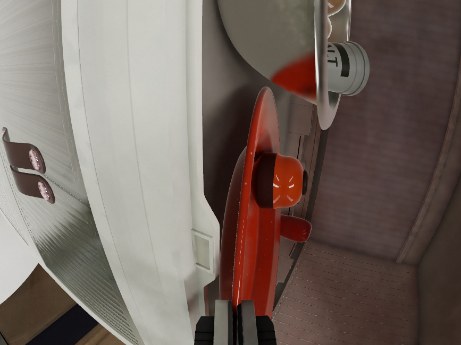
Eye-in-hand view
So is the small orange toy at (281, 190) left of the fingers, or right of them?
Right

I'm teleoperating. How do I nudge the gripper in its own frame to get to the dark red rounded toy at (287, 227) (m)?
Right by 0.086 metres, down by 0.127 metres and forward by 0.250 metres

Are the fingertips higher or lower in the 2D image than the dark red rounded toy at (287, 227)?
Lower

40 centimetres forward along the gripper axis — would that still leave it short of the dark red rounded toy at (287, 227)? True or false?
False

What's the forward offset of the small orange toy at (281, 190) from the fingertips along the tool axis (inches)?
5.1 inches

